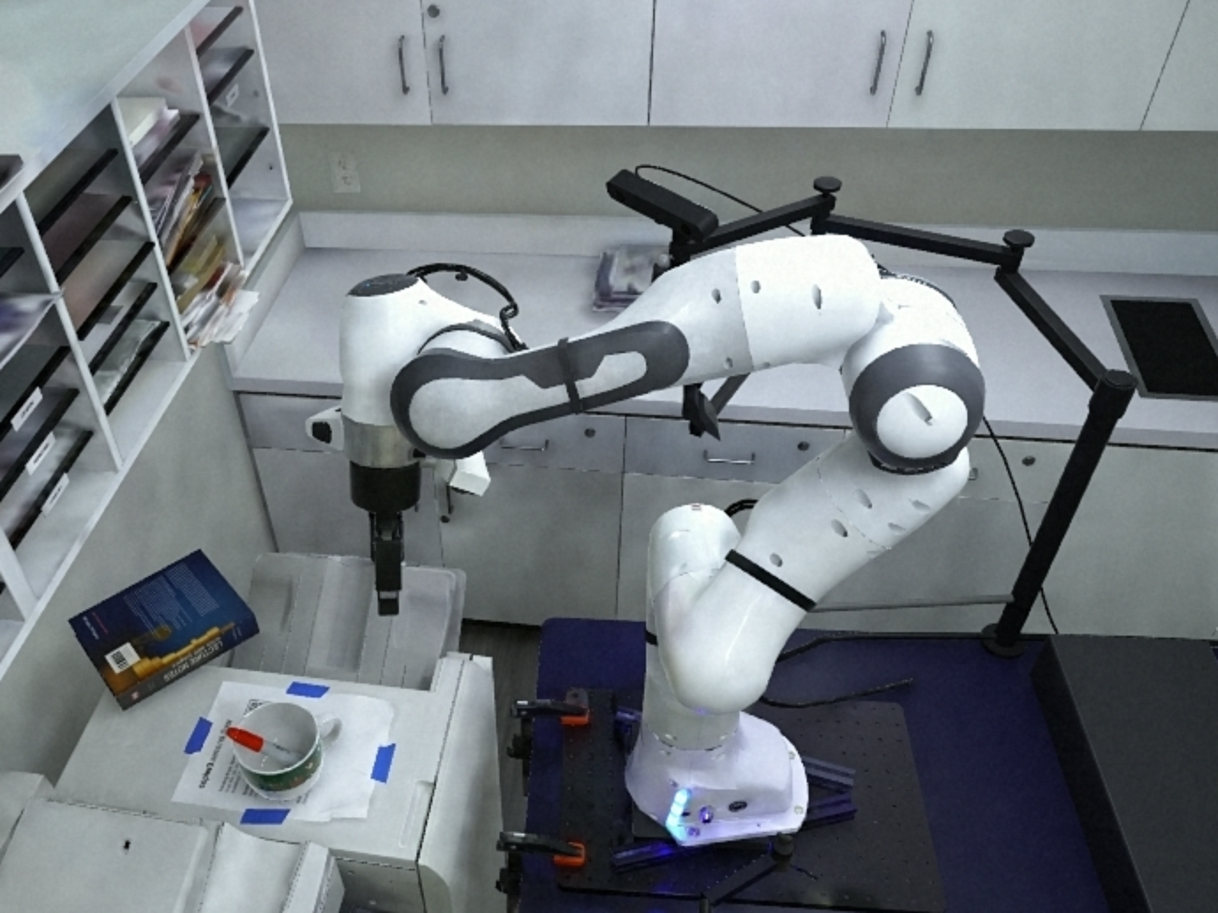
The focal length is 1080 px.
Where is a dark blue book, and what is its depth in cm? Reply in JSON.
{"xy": [168, 629], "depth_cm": 169.5}
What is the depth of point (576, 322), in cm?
253.6
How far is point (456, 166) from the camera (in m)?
2.66
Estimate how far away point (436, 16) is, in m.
2.10
